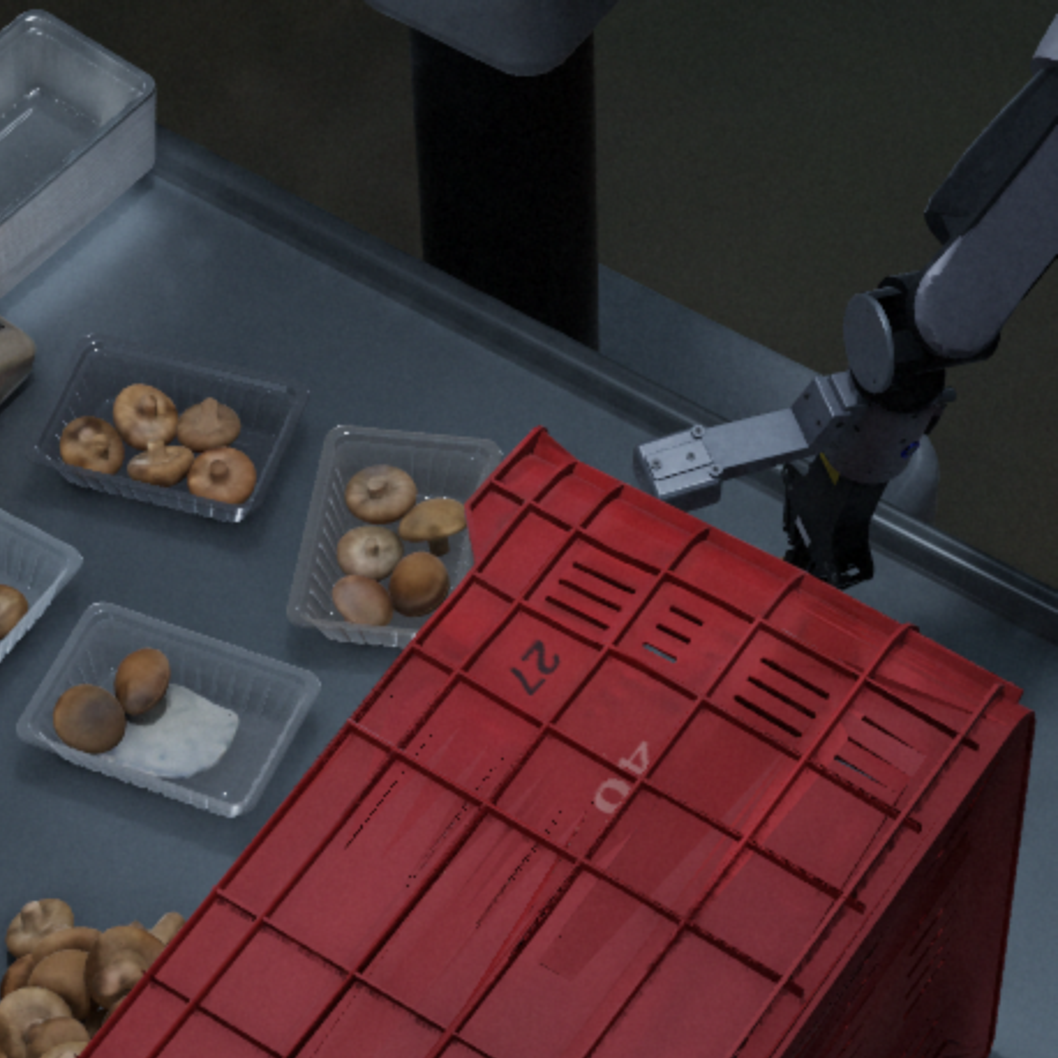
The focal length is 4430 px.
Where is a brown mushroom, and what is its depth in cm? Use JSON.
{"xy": [169, 472], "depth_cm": 294.4}
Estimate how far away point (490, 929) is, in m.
2.295
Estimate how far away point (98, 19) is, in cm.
431.3
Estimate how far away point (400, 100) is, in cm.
422.2
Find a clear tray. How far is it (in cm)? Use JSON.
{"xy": [264, 733], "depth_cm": 284.8}
